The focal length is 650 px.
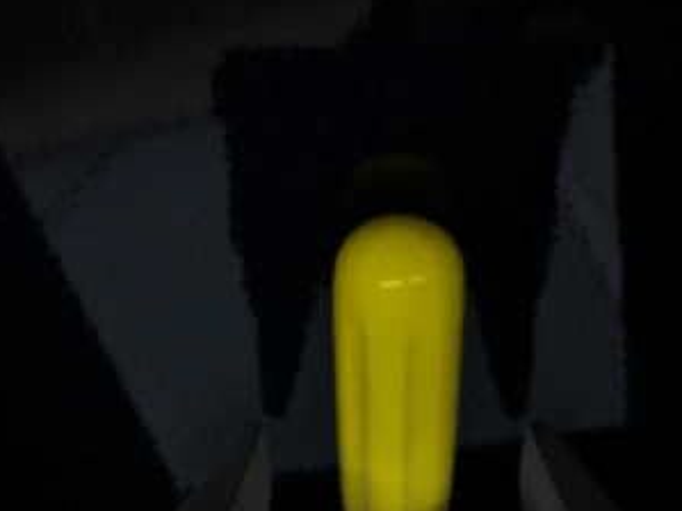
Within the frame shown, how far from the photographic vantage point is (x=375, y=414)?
0.087m

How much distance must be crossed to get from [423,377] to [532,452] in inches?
1.04

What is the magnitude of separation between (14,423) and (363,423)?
0.210 ft

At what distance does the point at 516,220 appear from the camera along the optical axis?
88mm

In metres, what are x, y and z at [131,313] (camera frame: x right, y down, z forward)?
(-0.031, 0.008, 0.103)

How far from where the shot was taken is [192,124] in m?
0.084

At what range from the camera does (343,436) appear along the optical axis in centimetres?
9.5

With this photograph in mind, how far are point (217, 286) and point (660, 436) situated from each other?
78 millimetres

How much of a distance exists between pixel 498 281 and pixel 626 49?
0.122 feet

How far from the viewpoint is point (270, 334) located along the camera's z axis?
10.3 cm

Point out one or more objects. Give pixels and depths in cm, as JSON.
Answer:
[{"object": "yellow handled screwdriver", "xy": [382, 457], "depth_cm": 9.1}]

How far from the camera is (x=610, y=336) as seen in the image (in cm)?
9.9

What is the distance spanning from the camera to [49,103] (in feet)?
0.274

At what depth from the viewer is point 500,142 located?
82 mm

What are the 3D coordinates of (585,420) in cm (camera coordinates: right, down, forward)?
(4.1, 2.7, 11.0)
